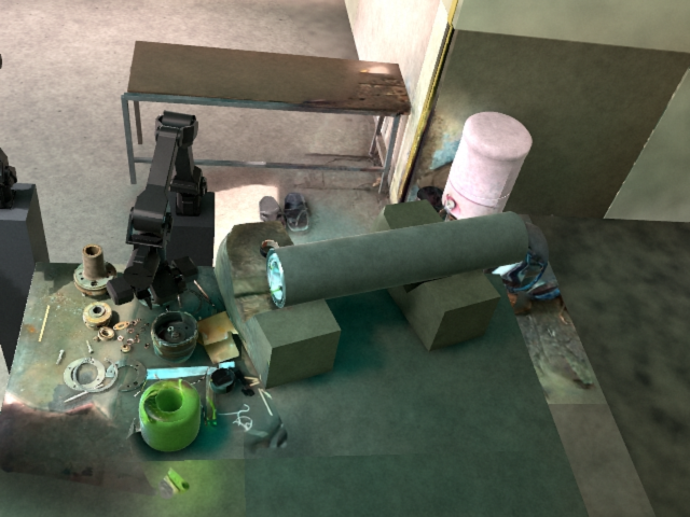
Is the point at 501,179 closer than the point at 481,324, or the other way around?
the point at 481,324

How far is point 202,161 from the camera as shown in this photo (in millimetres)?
3196

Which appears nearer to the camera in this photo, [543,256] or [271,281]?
[271,281]

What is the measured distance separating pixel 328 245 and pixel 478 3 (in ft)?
4.77

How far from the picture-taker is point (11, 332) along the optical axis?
204.5cm

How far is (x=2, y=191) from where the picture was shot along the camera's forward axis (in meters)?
1.74

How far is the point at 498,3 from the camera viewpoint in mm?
2581

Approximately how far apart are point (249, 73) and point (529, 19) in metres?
1.22

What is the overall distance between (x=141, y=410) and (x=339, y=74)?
89.17 inches

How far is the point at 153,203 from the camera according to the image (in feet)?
4.56

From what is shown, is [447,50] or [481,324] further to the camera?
[447,50]

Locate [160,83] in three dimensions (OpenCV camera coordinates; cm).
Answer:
(-77.6, -73.5, 297.7)

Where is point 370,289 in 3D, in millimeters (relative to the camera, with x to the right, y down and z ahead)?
(57, 69, 1591)

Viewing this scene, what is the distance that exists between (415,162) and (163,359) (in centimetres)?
185.9

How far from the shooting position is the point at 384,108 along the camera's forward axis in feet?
10.27

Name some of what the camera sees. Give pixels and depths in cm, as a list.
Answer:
- pink cylinder (470, 185): 283.7 cm
- cardboard sheet (212, 327): 157.0 cm
- tan pulley flange (93, 321): 153.3 cm
- light blue strip (202, 371): 152.8 cm
- large grey cylinder (304, 284): 149.8 cm

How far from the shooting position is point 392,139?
3.23 meters

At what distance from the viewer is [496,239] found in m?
1.68
